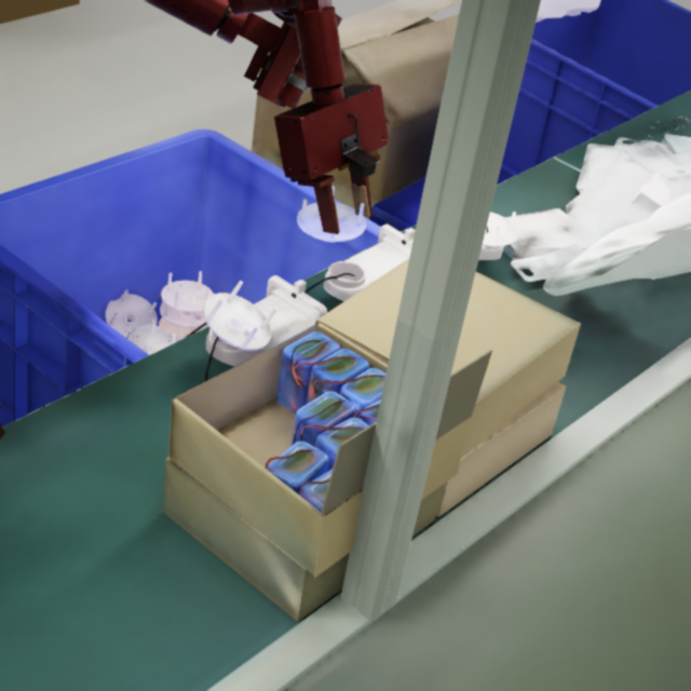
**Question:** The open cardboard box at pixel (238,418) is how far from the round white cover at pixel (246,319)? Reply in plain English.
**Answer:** Around 0.19 meters.

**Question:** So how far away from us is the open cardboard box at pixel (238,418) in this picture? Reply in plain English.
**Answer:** 1.38 meters, roughly.

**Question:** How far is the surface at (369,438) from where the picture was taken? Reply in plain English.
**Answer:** It's roughly 1.17 meters from the lens.

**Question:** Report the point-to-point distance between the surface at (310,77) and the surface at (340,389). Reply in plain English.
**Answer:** Just about 0.40 meters.

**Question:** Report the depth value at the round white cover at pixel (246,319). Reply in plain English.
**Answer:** It's roughly 1.54 meters from the lens.

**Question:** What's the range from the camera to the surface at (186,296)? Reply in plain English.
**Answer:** Its depth is about 2.16 meters.

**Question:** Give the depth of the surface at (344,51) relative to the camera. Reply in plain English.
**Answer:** Estimated at 2.88 meters.

